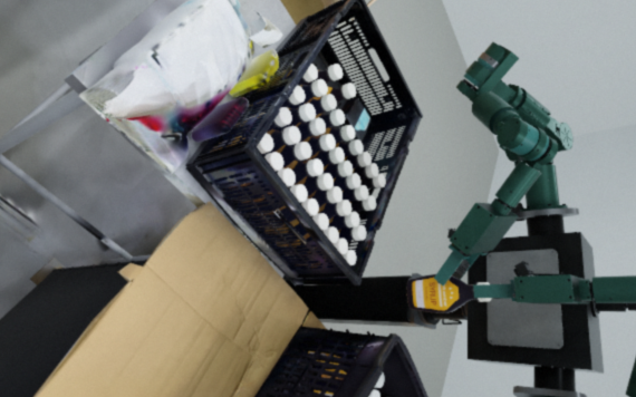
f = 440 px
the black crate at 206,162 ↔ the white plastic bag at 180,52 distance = 20.1 centimetres
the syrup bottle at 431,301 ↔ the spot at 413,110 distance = 65.6 centimetres
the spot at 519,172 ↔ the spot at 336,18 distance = 57.0 centimetres
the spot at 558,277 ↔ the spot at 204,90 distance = 70.4 centimetres
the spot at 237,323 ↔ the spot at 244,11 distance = 74.6 centimetres
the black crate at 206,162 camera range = 85.9 centimetres
